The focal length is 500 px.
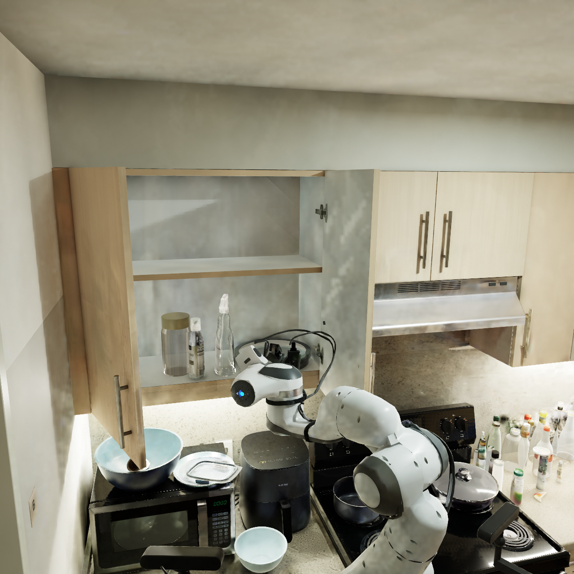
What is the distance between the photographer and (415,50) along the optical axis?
1109mm

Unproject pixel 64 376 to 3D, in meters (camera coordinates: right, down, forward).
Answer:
(-0.655, 0.264, 1.488)

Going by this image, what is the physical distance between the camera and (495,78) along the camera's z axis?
4.628 ft

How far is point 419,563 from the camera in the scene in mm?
996

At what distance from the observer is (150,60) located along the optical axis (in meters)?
1.221

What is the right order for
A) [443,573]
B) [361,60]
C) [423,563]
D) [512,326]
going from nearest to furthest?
[423,563] → [361,60] → [443,573] → [512,326]

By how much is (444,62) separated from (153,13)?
0.705 meters

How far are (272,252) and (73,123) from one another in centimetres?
85.3

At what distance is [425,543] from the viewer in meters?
0.966

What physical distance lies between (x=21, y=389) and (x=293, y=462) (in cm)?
113.5

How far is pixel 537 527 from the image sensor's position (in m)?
1.889

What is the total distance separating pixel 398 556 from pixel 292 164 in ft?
3.770

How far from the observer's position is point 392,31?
966 millimetres

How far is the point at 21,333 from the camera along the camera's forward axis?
1038 millimetres

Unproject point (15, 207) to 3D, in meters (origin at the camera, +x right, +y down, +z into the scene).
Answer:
(-0.558, -0.163, 1.035)

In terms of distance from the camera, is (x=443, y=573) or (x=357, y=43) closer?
(x=357, y=43)

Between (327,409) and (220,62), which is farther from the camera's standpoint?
(220,62)
